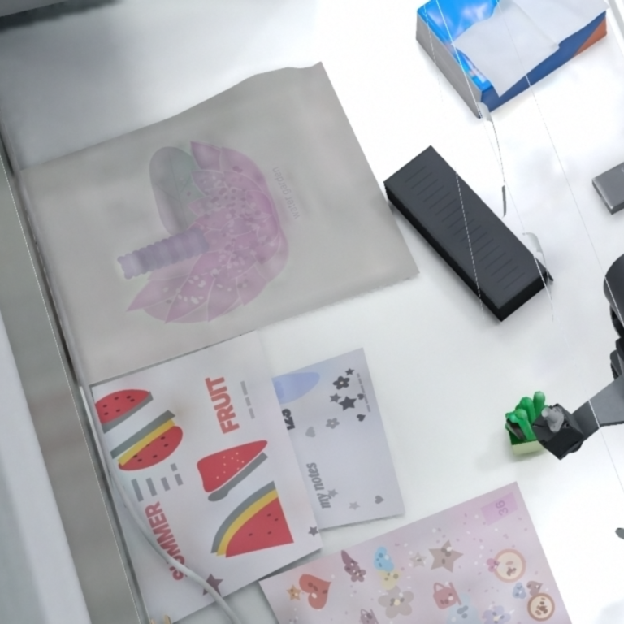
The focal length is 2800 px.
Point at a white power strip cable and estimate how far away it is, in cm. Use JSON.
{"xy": [136, 518], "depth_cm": 232.6}
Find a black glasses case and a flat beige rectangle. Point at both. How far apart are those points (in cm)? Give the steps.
Black glasses case: at (444, 216), depth ~ 235.8 cm
Flat beige rectangle: at (163, 200), depth ~ 243.7 cm
Gap across the image ~ 23.9 cm
Depth gap = 243.7 - 235.8 = 7.9 cm
Straight-line distance = sqrt(gap across the image**2 + depth gap**2) = sqrt(23.9**2 + 7.9**2) = 25.2 cm
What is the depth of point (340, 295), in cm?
237.8
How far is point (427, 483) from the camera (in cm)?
231.0
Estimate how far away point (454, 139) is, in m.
2.420
